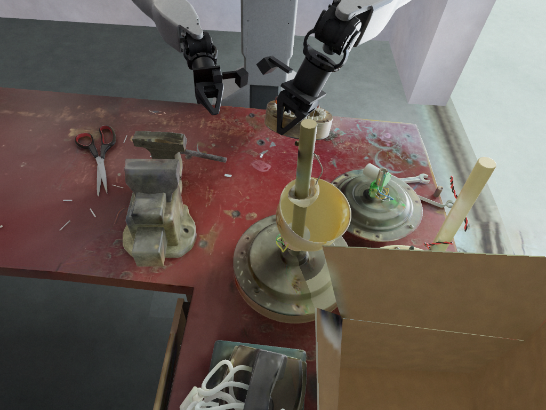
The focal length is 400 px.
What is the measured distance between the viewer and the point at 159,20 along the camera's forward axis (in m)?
1.049

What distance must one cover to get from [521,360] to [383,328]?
198 millimetres

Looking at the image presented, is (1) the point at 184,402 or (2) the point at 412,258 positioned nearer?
(2) the point at 412,258

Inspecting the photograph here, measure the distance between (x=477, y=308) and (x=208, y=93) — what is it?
749mm

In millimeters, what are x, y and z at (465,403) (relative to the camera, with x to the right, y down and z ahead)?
(315, 325, 652)

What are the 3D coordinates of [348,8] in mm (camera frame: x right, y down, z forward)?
(127, -330, 668)

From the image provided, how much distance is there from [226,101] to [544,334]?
1.543 meters

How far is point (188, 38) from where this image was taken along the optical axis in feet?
3.320

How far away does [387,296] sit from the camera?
1.680ft

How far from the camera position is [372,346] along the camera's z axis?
23.54 inches

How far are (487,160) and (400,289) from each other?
18.8 centimetres

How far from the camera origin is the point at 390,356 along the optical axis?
0.630 metres

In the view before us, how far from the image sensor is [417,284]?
0.505 m

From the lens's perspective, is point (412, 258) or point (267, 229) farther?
point (267, 229)

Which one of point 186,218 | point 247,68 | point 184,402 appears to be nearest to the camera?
point 184,402

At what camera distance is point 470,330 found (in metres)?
0.542

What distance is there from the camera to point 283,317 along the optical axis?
66.9 centimetres

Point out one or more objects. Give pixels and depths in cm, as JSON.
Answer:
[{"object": "cream fan motor", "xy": [441, 239], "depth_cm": 57.2}, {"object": "electrical appliance", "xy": [267, 375], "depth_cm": 49.1}, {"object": "bench vise", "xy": [154, 186], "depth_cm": 73.3}]
